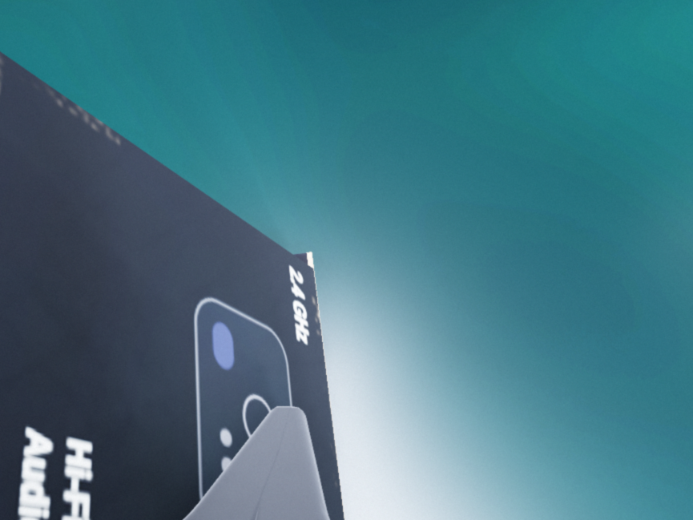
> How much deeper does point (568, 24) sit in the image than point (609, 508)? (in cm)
9 cm.
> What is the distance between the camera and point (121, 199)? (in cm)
13 cm.
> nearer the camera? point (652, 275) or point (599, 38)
Point (652, 275).
